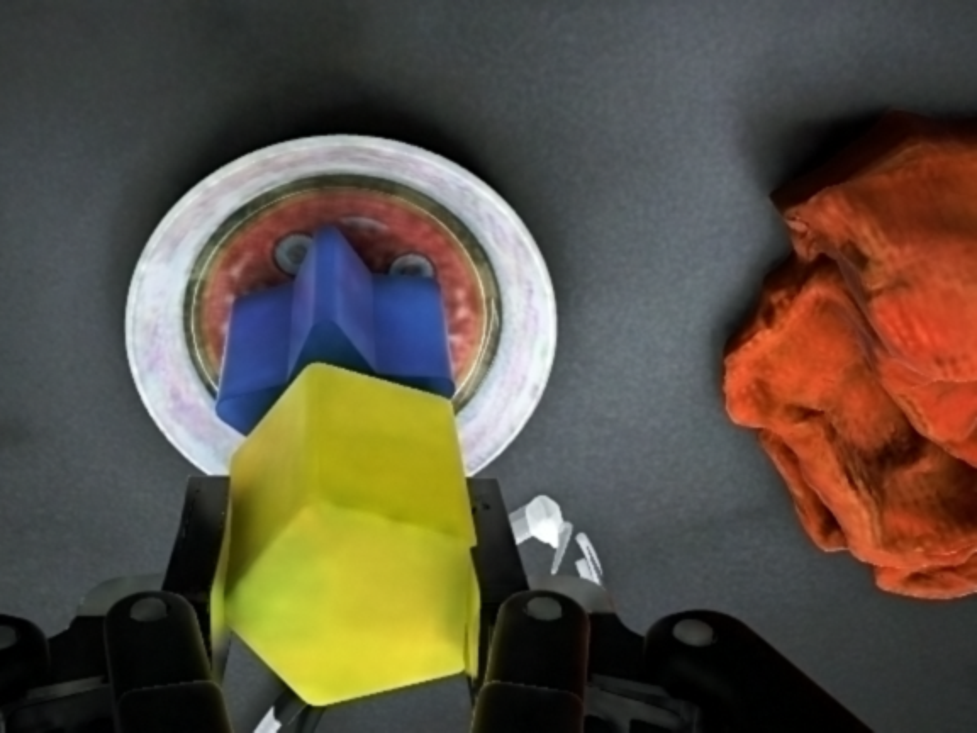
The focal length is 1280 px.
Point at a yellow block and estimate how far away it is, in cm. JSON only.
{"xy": [384, 574], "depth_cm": 18.8}
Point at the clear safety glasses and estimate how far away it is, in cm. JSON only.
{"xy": [531, 523], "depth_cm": 29.1}
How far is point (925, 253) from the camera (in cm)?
22.6
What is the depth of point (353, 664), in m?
0.20
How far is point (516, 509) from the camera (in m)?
0.30
